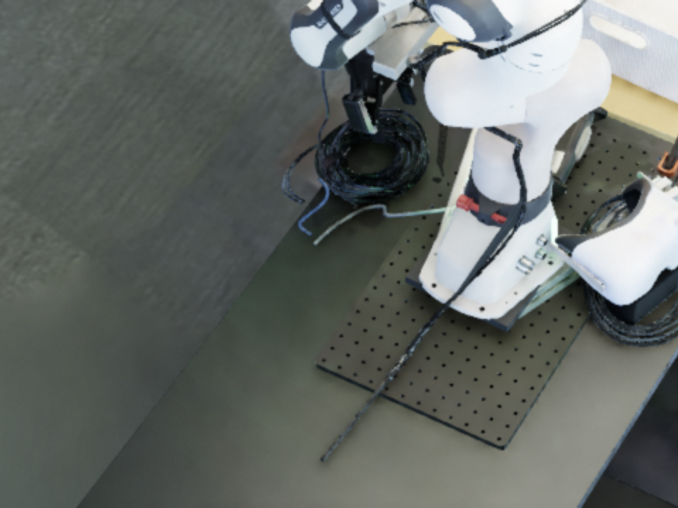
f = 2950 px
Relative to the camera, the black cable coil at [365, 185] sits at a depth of 4.40 m.
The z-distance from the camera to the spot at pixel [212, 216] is 5.56 m.
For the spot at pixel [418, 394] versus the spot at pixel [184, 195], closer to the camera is the spot at pixel [418, 394].
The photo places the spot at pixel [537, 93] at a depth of 3.99 m.
